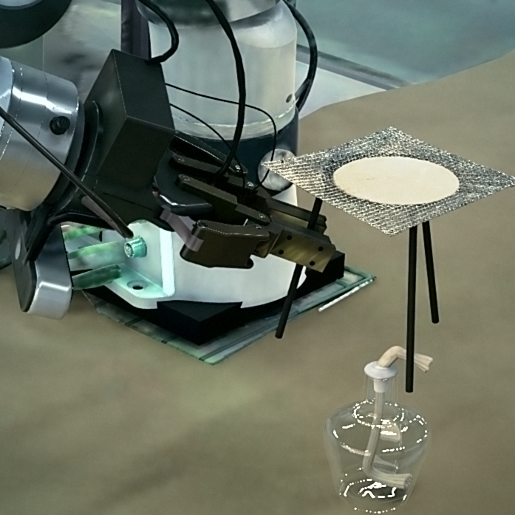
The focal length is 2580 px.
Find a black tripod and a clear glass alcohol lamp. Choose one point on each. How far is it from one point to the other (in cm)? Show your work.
Black tripod: pixel (409, 343), depth ≈ 169.8 cm
Clear glass alcohol lamp: pixel (387, 451), depth ≈ 175.2 cm
Gap across the image ≈ 7.6 cm
Depth gap = 175.2 - 169.8 = 5.4 cm
Straight-line distance = √(gap across the image² + depth gap²) = √(7.6² + 5.4²) = 9.3 cm
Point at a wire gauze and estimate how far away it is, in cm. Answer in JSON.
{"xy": [394, 176], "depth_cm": 169.6}
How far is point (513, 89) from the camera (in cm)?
247.7
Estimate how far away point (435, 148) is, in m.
1.74
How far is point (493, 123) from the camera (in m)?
2.40
